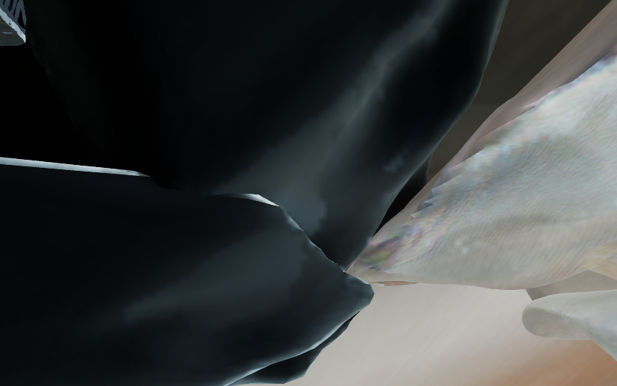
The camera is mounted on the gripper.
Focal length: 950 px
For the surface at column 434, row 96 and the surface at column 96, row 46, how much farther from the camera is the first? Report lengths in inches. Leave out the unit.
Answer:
2.5
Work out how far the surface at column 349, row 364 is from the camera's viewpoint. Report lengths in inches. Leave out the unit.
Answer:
24.4
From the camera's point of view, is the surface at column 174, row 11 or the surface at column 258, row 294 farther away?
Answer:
surface at column 258, row 294
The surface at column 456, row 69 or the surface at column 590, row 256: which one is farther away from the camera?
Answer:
surface at column 590, row 256
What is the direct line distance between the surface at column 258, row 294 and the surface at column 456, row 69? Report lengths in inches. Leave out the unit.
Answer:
3.4
